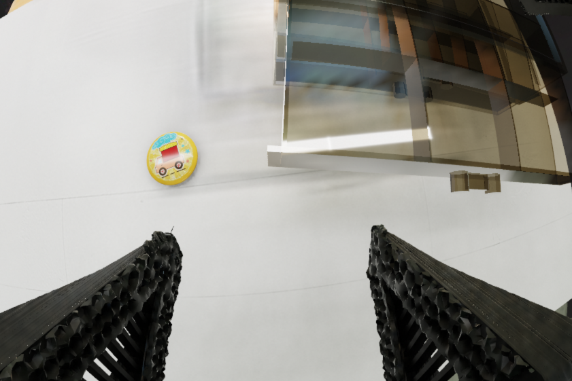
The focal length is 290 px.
Exceeds 30 mm in width: the round yellow cartoon badge? True or false? -> true
Compare the depth of the round yellow cartoon badge and the translucent brown drawer box. Which is farther? -> round yellow cartoon badge
